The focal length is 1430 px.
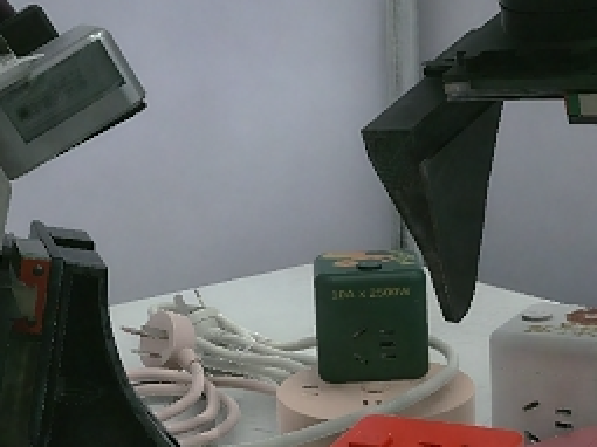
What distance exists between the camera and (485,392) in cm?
80.7

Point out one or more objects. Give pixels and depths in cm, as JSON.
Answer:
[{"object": "dark green plug cube", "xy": [352, 340], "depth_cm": 72.8}]

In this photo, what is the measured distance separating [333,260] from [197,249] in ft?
1.264

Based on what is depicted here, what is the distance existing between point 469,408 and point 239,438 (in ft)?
0.410

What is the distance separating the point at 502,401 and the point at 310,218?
584 millimetres

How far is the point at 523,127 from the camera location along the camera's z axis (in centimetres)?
109.7

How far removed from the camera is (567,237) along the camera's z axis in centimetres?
107.6

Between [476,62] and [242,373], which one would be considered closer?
[476,62]

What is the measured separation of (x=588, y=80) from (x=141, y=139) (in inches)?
25.82

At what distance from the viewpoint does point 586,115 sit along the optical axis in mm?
470

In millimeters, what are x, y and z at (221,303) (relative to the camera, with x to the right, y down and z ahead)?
(-55, 57, 1023)

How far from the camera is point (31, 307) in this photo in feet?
1.184

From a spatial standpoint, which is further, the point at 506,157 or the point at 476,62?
the point at 506,157

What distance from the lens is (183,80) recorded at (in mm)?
1098

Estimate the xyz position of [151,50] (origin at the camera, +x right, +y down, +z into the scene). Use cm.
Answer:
(-11.1, -13.0, 107.8)

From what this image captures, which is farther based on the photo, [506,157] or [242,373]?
[506,157]

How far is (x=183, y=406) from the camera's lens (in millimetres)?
761

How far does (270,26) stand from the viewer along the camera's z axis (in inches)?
44.70
